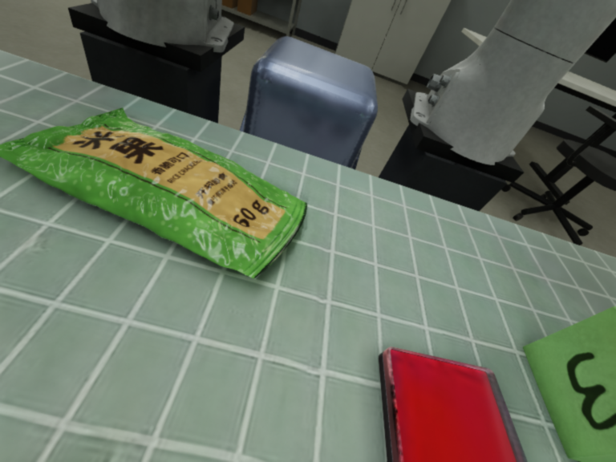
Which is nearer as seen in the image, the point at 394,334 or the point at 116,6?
the point at 394,334

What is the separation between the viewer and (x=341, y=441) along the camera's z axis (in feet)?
0.480

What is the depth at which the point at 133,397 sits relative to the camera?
13.4cm

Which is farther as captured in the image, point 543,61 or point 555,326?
point 543,61

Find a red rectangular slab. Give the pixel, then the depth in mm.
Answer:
(387, 447), 148 mm

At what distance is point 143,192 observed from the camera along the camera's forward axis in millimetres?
190

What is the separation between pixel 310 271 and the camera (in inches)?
8.40

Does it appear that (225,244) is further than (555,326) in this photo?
No

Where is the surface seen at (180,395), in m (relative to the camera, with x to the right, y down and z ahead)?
(-0.064, 0.082, 0.140)

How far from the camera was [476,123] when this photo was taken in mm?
392

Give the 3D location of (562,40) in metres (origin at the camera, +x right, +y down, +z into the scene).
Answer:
(0.290, -0.217, 0.318)

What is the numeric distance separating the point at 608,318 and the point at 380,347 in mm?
142

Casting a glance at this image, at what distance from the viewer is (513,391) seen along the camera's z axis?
0.639ft

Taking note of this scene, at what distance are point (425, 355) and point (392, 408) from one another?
42 millimetres

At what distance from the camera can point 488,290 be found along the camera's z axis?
256mm

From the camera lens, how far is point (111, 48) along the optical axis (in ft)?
1.224

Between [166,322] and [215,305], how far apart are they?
0.028 m

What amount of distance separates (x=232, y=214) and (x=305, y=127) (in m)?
0.301
